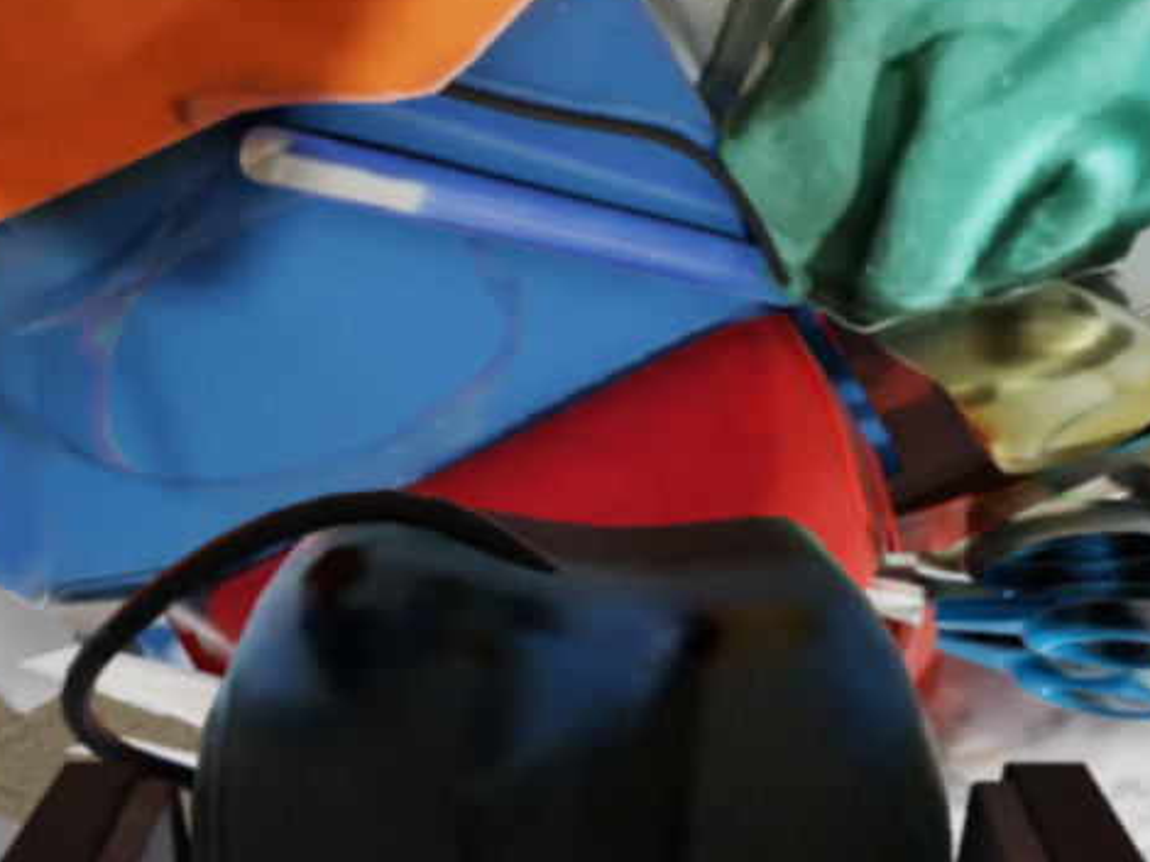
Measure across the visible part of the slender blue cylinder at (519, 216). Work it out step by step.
True size ≈ 13.2 cm
Opposite edges: (242, 147), (809, 289)
Size in pixels = √((809 - 242)² + (289 - 147)²) = 585 px
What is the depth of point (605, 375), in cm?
29.8
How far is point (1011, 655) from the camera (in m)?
0.25
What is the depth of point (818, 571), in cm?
8.9
